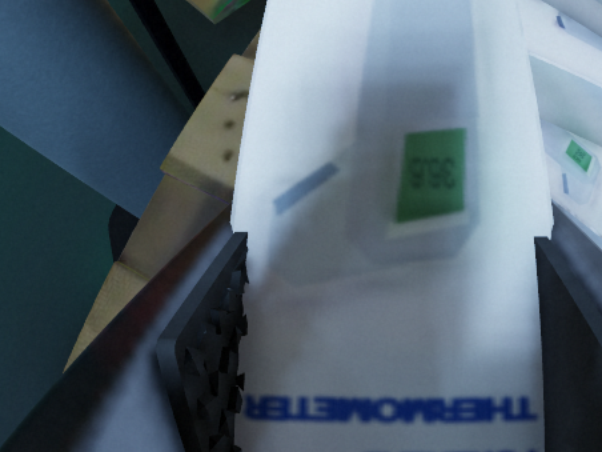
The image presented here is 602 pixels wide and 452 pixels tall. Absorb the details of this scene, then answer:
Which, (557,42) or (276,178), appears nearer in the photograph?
(276,178)

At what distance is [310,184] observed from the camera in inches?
2.81

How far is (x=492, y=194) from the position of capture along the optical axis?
0.218ft

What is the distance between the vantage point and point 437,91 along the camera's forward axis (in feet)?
0.244

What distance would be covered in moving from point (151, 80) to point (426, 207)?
0.576 metres

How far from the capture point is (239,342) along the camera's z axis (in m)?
0.062

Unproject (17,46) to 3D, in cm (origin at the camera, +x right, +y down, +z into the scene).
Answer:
(-24.4, -15.5, 37.6)

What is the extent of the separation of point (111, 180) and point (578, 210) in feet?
1.834

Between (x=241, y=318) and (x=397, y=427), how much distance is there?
2.4cm

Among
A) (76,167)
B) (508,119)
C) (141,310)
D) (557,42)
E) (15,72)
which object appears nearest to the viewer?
(141,310)

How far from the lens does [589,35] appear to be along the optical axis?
0.632 ft

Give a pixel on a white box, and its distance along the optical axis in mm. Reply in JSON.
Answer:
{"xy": [394, 162], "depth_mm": 71}

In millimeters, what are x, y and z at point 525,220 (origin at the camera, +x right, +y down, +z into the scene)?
(30, -1, 64)

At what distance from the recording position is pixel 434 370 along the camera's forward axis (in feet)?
0.194

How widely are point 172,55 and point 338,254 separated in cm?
101.7

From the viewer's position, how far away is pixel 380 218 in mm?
68

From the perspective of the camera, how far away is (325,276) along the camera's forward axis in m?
0.066

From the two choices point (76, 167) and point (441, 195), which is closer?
point (441, 195)
